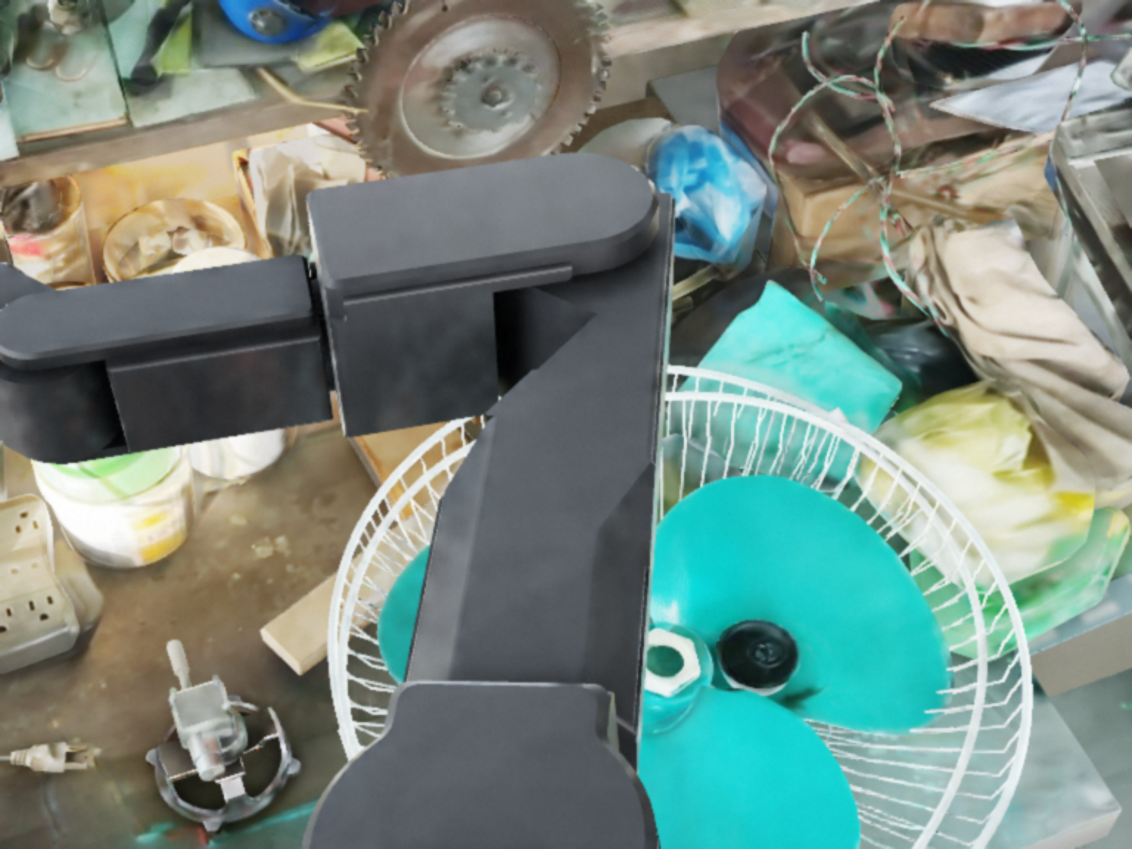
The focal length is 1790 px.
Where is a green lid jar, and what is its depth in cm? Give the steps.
Pixel: (174, 498)
Edge pixels: (72, 548), (194, 490)
Size in pixels = √((194 - 72)² + (548 - 490)²) = 135 px
True size ≈ 9.6 cm
Distance = focal length · true size / size in pixels = 1790 · 9.6 / 135 = 127.3 cm
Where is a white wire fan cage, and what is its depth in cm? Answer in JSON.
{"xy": [985, 834], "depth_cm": 103.2}
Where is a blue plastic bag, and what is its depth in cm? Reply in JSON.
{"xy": [700, 171], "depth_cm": 139.3}
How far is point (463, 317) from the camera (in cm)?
83.6
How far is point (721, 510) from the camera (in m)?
1.199
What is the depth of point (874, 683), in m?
1.154
